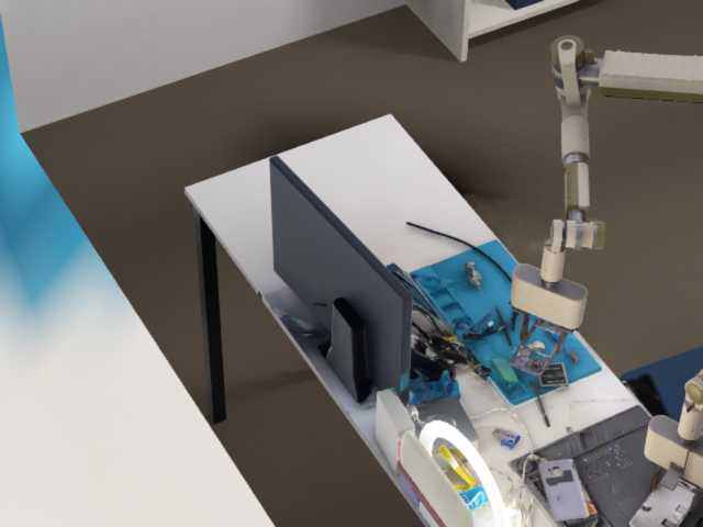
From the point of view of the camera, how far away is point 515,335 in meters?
3.706

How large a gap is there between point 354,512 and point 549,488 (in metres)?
1.039

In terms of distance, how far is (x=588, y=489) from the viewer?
3427 millimetres

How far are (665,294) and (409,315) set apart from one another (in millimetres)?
1762

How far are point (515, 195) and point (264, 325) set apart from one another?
0.883 metres

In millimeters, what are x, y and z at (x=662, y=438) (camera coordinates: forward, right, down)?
(3279, 574, 323)

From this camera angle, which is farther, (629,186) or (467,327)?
(629,186)

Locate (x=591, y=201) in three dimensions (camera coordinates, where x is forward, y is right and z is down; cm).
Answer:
(516.2, 69.6, -18.0)

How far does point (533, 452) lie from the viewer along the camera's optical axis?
3.486 m

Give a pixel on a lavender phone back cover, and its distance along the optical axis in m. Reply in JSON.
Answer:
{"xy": [568, 499], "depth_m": 3.393}

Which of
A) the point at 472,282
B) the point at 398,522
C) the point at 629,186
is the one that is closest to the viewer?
the point at 472,282

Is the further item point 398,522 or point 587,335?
point 587,335

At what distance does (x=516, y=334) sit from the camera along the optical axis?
370.8 cm

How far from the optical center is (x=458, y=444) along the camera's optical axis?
10.408 ft

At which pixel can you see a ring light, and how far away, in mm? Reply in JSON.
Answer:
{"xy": [497, 507], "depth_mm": 3132}

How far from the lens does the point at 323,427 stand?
4553 mm

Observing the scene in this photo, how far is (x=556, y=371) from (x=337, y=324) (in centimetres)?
47.1

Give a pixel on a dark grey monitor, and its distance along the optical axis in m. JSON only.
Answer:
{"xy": [313, 244], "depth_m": 3.523}

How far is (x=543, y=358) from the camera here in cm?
366.1

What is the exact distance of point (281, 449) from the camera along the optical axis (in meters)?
4.501
